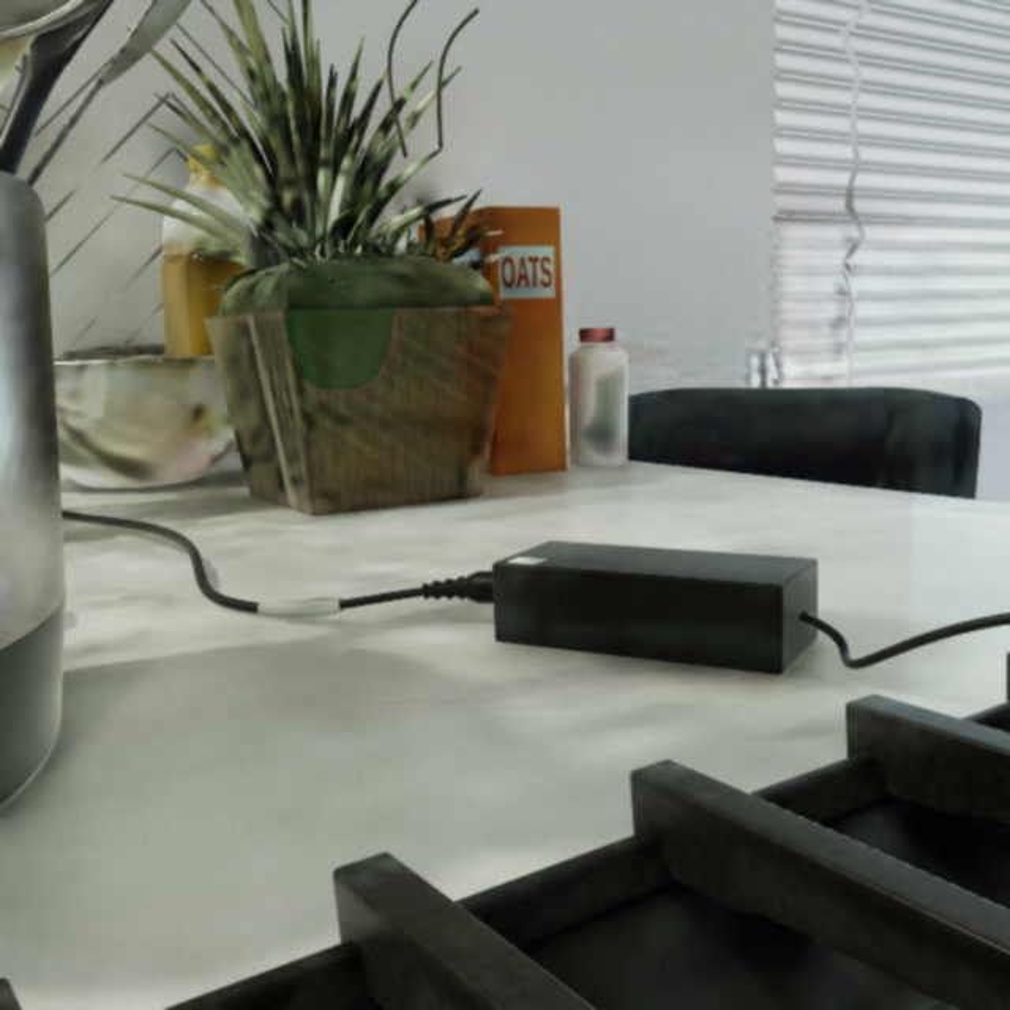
Okay, and how long is the white bottle @ (600, 425)?
a: 11.5 centimeters
b: 6.2 centimeters

a

Estimate the white bottle @ (600, 425)'s real width, not how big it looks in the image.
a: 5.0 centimeters
b: 10.2 centimeters

a

Of the two, the power adapter @ (636, 605) and the black stovetop grate, which one is farther back?
a: the black stovetop grate
b: the power adapter

b

